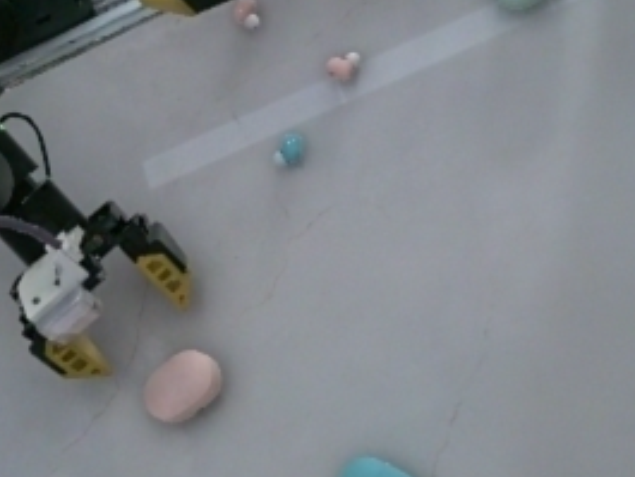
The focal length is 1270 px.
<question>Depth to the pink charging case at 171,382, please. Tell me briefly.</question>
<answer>It's about 37.0 in away.</answer>
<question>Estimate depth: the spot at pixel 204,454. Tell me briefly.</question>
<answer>Somewhere near 37.4 in.</answer>
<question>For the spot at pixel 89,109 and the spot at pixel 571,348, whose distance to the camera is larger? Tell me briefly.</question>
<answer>It would be the spot at pixel 89,109.</answer>
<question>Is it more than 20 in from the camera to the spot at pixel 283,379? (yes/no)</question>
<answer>Yes</answer>
